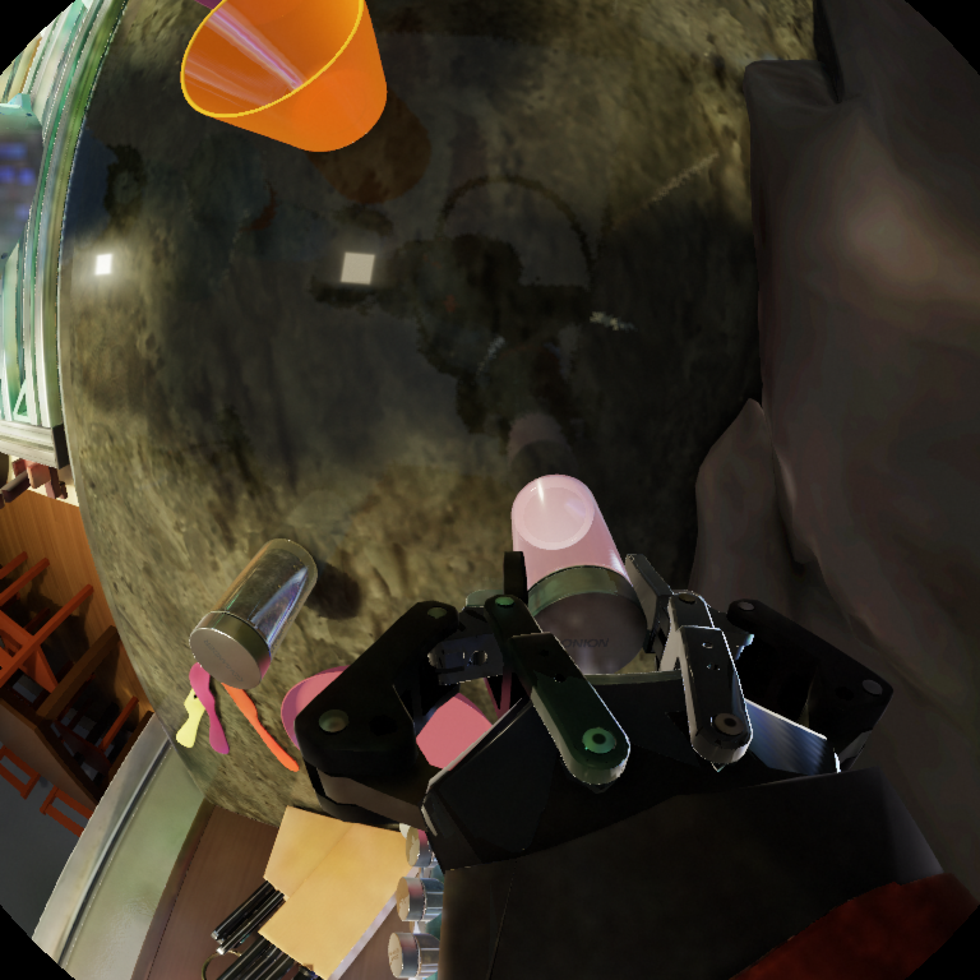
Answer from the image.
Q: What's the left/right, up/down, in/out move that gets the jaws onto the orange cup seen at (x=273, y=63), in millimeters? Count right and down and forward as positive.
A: [-135, -242, 17]
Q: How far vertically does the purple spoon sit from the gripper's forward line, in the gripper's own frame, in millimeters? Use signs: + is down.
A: 201
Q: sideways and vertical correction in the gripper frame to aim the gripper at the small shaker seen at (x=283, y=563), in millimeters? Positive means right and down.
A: [-152, 27]
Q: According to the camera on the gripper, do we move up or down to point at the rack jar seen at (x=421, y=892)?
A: down
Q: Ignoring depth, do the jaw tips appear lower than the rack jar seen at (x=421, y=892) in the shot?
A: no
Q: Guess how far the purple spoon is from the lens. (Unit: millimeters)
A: 326
